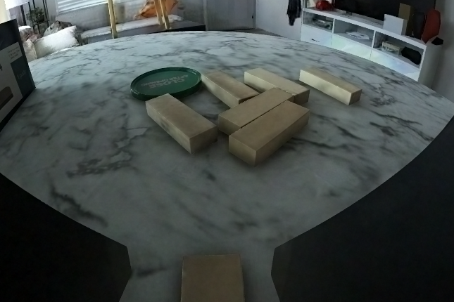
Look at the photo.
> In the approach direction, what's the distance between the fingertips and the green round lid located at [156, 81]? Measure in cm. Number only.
22.3
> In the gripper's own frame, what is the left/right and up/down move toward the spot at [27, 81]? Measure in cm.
27.2 left, 8.7 up
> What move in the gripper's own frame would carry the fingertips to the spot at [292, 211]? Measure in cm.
5.0 right, 1.2 down, 5.8 forward
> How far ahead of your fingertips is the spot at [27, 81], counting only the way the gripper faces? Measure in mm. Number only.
228
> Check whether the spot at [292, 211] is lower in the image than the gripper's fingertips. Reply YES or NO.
NO
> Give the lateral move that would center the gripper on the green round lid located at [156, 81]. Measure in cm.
6.1 left
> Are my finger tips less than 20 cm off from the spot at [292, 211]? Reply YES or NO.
YES
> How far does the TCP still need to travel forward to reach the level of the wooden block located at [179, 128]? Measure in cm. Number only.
11.2
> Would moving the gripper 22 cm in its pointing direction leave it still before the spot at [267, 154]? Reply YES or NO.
NO
